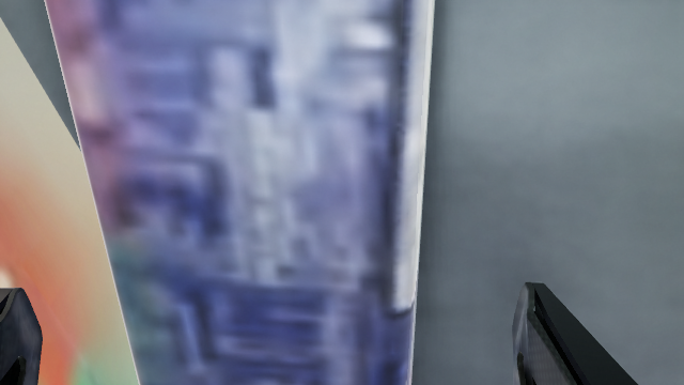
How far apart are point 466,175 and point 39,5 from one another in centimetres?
10.4

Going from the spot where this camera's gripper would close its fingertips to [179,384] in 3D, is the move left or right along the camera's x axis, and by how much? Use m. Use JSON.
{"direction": "left", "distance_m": 0.030}

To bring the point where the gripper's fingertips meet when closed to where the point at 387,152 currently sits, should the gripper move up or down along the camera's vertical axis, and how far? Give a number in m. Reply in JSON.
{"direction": "up", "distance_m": 0.030}

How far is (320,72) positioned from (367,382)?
81 millimetres

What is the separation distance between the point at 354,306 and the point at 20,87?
134mm

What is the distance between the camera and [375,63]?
0.409ft

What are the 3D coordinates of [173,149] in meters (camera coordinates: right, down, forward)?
(-0.033, -0.009, 0.141)

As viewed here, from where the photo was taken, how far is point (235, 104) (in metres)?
0.133

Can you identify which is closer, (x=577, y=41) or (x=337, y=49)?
(x=337, y=49)

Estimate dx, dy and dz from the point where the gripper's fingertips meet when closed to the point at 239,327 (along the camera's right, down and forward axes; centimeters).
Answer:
(-1.3, 0.9, 3.9)

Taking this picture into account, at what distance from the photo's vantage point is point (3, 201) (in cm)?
20.7

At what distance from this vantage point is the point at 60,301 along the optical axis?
0.729 feet

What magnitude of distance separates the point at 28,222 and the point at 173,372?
0.236ft

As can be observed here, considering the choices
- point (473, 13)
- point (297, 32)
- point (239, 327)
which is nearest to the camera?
point (297, 32)

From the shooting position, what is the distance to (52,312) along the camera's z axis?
21.8 centimetres

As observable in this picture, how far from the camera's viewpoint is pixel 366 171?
0.451 feet

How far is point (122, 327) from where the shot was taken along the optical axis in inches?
9.98

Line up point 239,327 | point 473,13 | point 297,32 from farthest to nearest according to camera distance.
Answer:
1. point 239,327
2. point 473,13
3. point 297,32

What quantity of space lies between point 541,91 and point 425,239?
0.048 metres

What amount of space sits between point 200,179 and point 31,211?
9.8cm

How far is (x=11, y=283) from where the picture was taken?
204mm

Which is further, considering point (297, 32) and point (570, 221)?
point (570, 221)

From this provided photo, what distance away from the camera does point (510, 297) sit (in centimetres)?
18.8

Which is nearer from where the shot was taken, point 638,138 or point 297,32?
point 297,32

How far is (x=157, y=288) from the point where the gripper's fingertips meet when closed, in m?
0.047

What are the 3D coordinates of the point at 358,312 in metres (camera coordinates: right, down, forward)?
(0.004, 0.027, 0.159)

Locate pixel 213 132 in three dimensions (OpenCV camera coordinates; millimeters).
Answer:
(-25, -12, 138)
